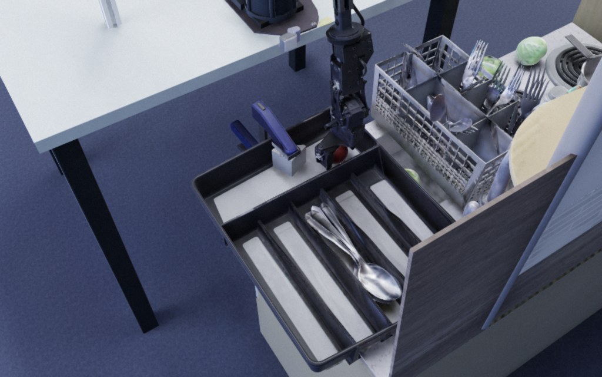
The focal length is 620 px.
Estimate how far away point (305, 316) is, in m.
0.883
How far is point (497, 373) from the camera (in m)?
1.289
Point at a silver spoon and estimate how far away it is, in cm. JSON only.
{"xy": [381, 279], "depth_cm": 89.6}
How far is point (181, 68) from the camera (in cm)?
97.7
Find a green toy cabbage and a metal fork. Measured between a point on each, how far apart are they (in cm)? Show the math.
Green toy cabbage: at (532, 50), depth: about 115.5 cm
Metal fork: at (529, 106), depth: about 95.4 cm
Gap across the image: about 15.3 cm
Depth gap = 115.5 - 95.4 = 20.1 cm
Total distance = sqrt(gap across the image^2 + depth gap^2) = sqrt(15.3^2 + 20.1^2) = 25.3 cm
